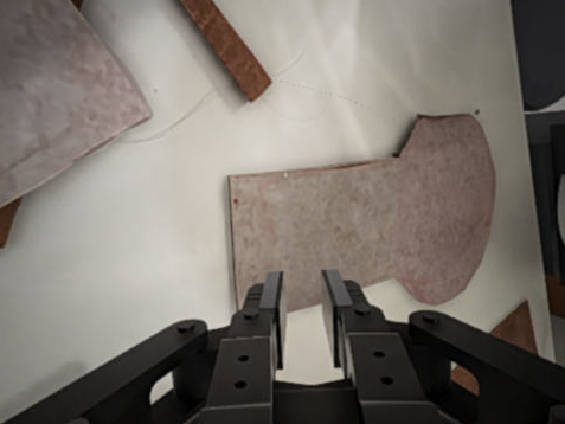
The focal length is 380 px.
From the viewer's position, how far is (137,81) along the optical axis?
0.185 m

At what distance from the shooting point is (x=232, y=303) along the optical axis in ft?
0.737

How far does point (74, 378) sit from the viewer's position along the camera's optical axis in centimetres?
19.0

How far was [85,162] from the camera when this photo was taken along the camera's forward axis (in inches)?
7.06

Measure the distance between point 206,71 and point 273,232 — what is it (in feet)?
0.319

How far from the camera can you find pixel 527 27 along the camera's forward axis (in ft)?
2.402

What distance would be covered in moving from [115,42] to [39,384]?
0.169 metres

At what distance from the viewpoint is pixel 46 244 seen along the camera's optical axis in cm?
17.7

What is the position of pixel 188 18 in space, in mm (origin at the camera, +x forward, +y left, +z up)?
(192, 48, 98)

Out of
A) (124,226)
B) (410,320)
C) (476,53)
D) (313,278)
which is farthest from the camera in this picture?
(476,53)

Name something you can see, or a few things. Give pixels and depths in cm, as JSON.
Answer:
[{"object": "brown leather scrap", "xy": [201, 0], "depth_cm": 18.8}]

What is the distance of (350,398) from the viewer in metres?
0.077

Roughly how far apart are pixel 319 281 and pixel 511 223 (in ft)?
0.678

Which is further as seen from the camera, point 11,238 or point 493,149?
point 493,149

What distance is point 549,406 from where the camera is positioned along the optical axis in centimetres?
7.4

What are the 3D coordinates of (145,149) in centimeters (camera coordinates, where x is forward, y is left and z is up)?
(19.1, 6.9, 3.1)

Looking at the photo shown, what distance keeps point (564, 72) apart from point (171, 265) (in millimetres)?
951

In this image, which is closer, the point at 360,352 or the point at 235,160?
the point at 360,352
